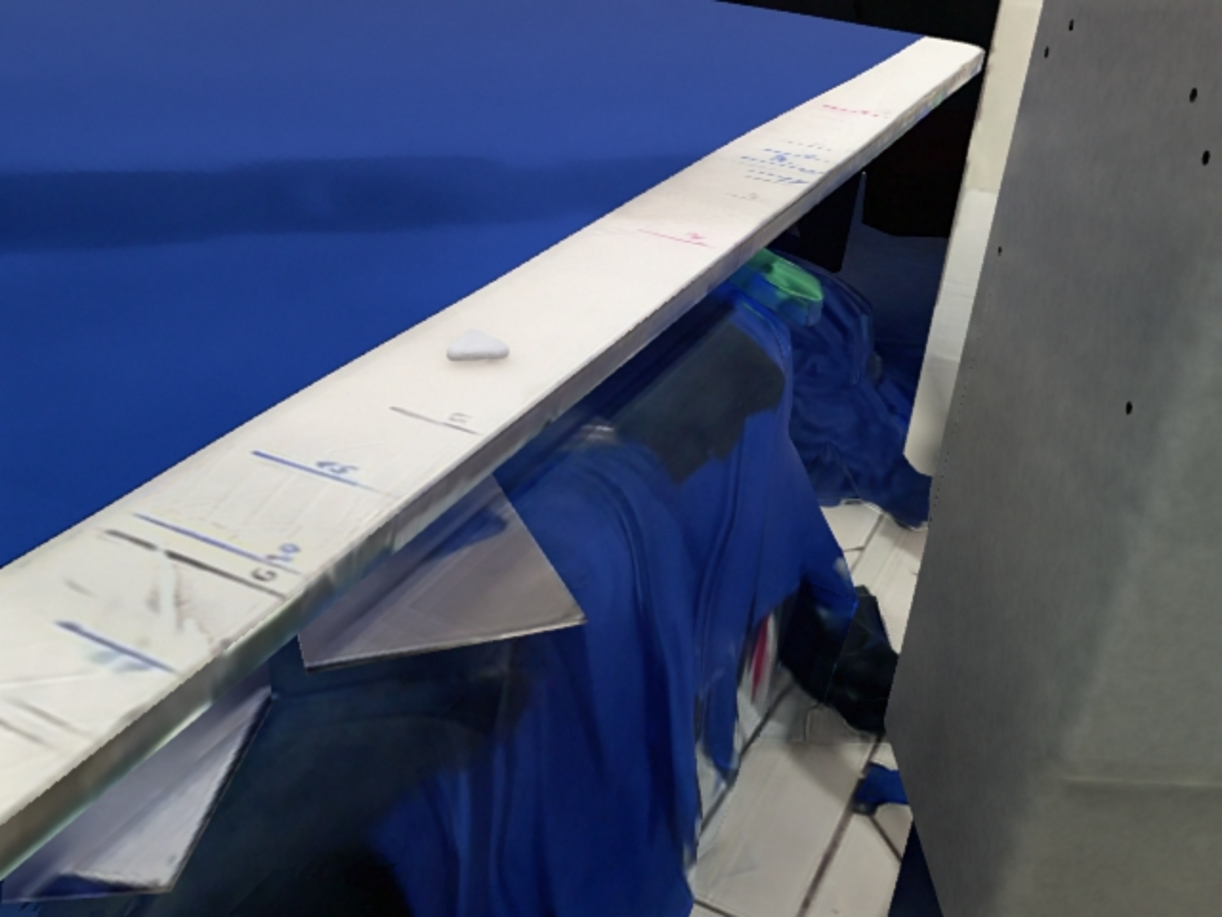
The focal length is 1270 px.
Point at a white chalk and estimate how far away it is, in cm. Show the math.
Location: (480, 341)
Opposite edges: (450, 344), (505, 344)
Apparent span = 505 − 450 = 55 px
Physical span ≈ 2.4 cm
Depth = focal length × physical span / apparent span = 1270 × 2.4 / 55 = 55.4 cm
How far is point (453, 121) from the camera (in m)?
0.890
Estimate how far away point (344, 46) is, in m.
1.070
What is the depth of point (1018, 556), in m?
0.463
